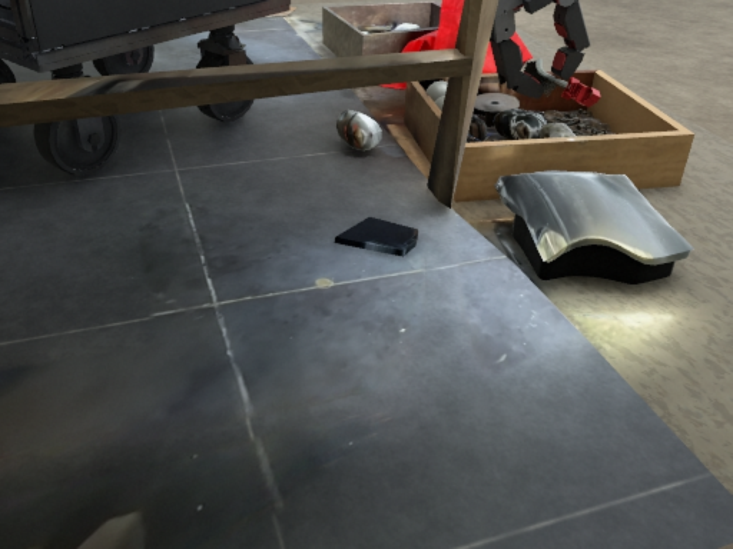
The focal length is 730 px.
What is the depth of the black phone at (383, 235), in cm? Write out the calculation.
Real size ≈ 10.7 cm
Opposite edges: (348, 229), (416, 242)
Size in pixels = √((416 - 348)² + (242 - 229)²) = 69 px
Distance from the camera = focal length · real size / size in pixels = 730 · 10.7 / 69 = 113.2 cm
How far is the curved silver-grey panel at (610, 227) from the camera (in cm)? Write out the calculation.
Real size ≈ 22.9 cm
Opposite edges: (514, 223), (675, 231)
Size in pixels = √((675 - 514)² + (231 - 223)²) = 161 px
Distance from the camera = focal length · real size / size in pixels = 730 · 22.9 / 161 = 103.8 cm
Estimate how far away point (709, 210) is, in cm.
124.1
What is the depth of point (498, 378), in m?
0.834
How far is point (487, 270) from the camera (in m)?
1.024
